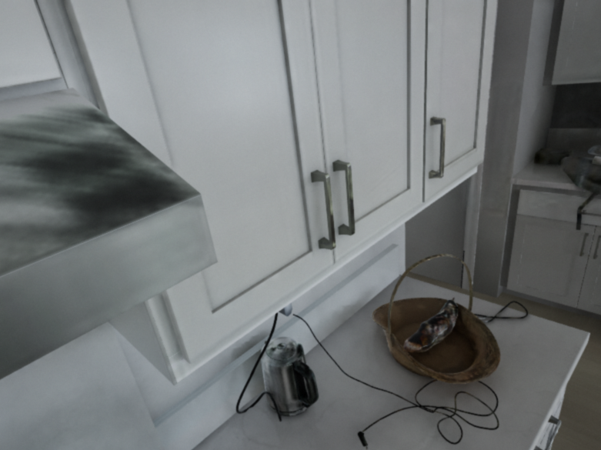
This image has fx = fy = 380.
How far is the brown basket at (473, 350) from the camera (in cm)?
120.3
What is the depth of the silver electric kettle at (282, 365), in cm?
106.8
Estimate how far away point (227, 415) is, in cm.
111.4
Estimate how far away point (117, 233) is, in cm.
25.0
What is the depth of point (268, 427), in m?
1.07
